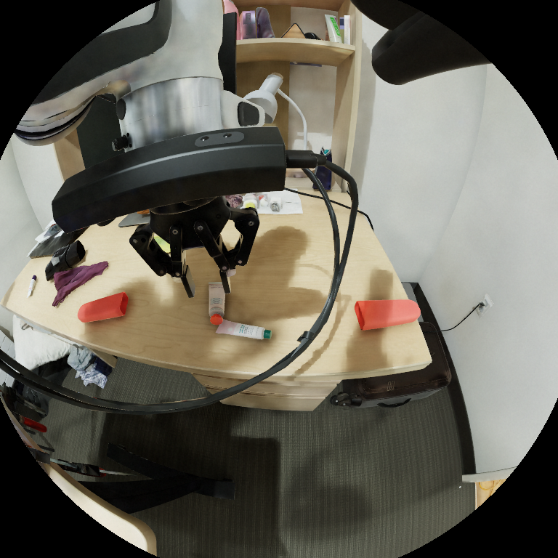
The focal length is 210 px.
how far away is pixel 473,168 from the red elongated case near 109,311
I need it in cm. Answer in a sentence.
distance from the red elongated case near 109,311 to pixel 473,168 is roughly 143.9cm
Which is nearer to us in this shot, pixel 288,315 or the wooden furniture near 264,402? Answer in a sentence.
Measured from the camera, the closer of pixel 288,315 and the wooden furniture near 264,402 is pixel 288,315.
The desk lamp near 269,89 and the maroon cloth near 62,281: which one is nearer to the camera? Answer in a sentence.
From the camera's viewpoint, the closer of the desk lamp near 269,89 and the maroon cloth near 62,281 is the maroon cloth.
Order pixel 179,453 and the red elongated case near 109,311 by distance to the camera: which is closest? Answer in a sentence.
Of pixel 179,453 and the red elongated case near 109,311, the one in front from the camera's view is the red elongated case near 109,311.
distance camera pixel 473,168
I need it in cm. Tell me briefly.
The camera is separated from pixel 473,168 by 62.0cm.
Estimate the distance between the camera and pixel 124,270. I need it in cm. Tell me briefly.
From the viewpoint of this photo, pixel 124,270 is 34.7cm away.
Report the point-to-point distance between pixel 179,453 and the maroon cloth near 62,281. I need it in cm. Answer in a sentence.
The 3D distance between pixel 179,453 and the maroon cloth near 62,281 comes to 84.4cm.
